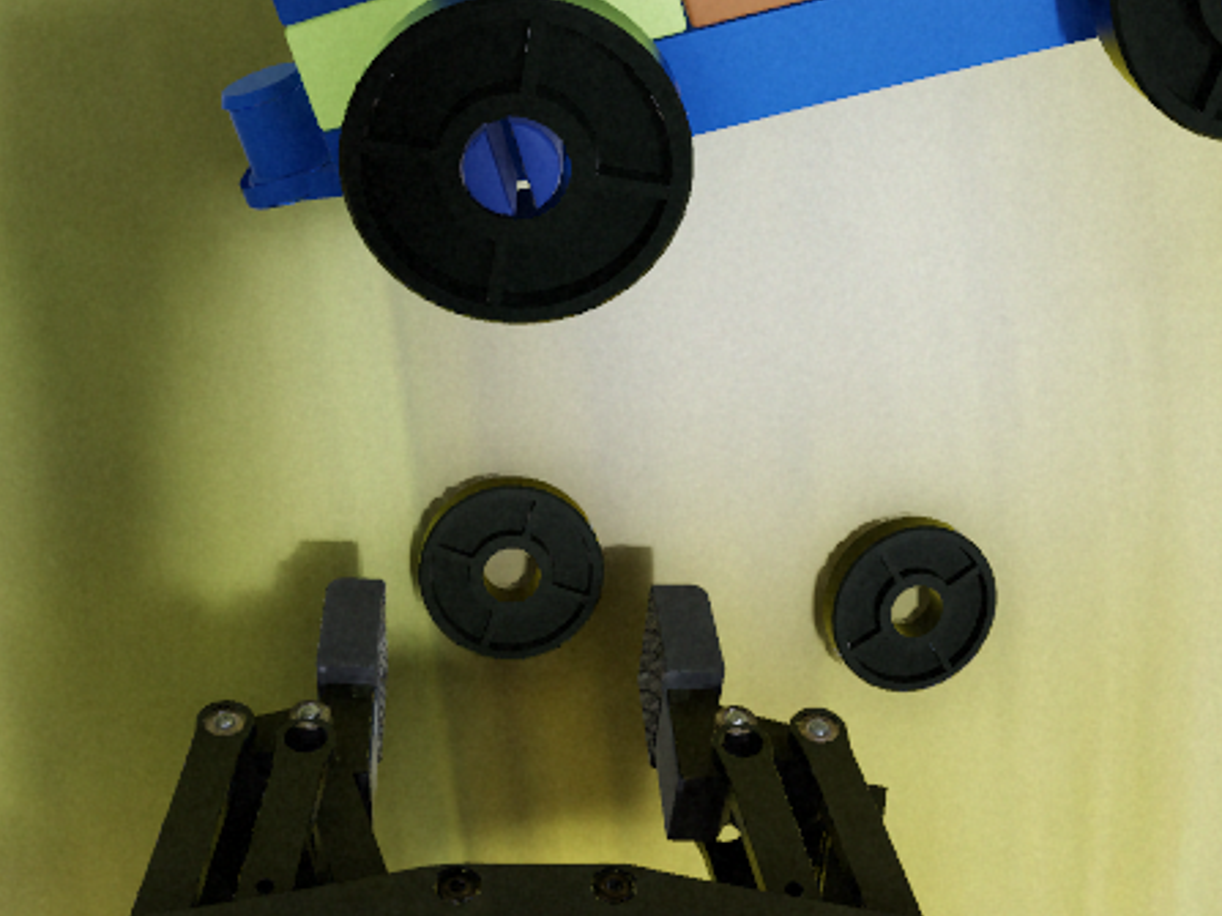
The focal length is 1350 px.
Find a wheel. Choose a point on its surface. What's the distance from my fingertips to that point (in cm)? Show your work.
Where the fingertips would meet: pixel (516, 648), depth ≈ 18.1 cm
Wheel: pixel (457, 605), depth ≈ 19.5 cm
Forward = object depth - fingertip depth = 19.5 - 18.1 = 1.4 cm
Right of the fingertips ≈ -0.8 cm
Down from the fingertips ≈ -0.3 cm
Total distance = √(forward² + right² + down²) = √(1.4² + (-0.8)² + (-0.3)²) = 1.6 cm
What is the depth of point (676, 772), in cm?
15.4
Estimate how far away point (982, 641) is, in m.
0.192
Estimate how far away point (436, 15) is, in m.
0.095
